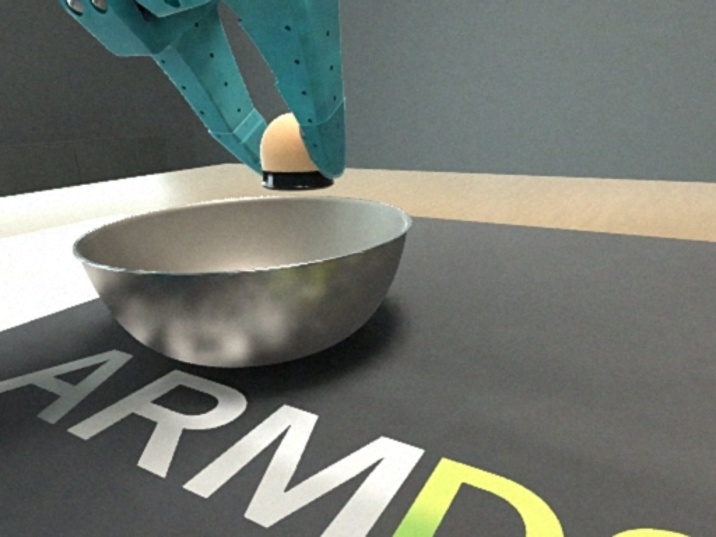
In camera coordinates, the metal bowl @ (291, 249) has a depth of 250 millimetres.
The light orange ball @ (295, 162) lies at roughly 170 millimetres from the camera.
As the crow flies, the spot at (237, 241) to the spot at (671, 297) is 200 millimetres.
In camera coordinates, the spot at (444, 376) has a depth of 165 millimetres.
